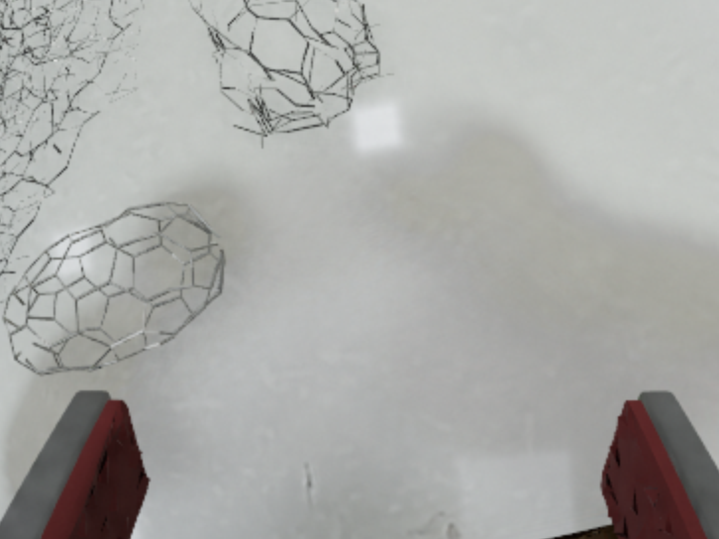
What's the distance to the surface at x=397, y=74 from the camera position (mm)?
194
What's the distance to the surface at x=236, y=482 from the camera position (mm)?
184
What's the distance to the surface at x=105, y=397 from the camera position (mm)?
80
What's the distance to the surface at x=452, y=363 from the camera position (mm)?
175
